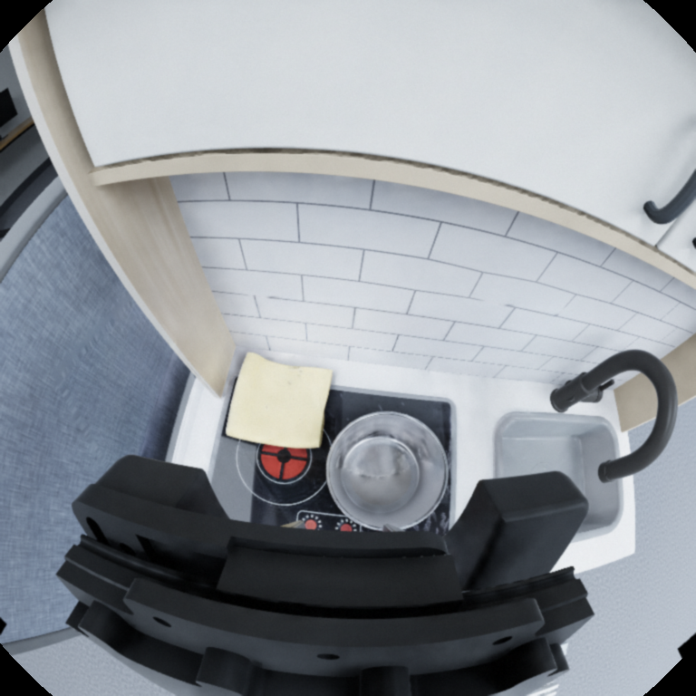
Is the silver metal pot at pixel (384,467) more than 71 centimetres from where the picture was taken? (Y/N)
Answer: N
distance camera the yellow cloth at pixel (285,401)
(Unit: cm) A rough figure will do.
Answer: around 35 centimetres
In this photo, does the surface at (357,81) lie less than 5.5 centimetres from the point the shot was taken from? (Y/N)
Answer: N
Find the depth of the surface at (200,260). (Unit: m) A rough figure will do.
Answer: around 0.25 metres
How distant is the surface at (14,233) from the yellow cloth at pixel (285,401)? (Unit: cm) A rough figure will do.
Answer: around 33 centimetres
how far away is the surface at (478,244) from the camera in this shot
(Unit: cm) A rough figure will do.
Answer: around 21 centimetres
